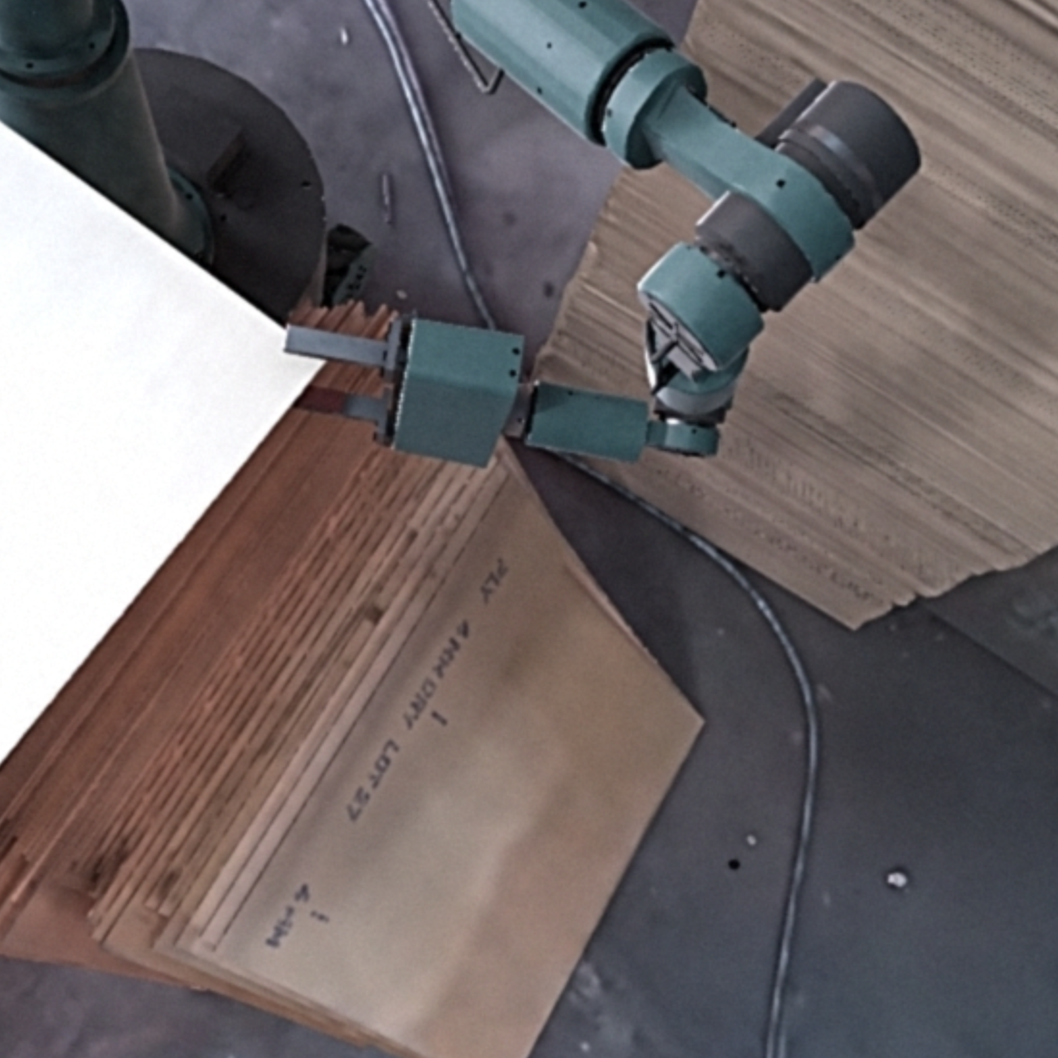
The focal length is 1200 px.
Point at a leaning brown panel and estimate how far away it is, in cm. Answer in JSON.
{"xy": [449, 872], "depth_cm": 146.2}
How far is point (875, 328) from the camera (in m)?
1.14
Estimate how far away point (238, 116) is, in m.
1.61
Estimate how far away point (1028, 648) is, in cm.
183.5
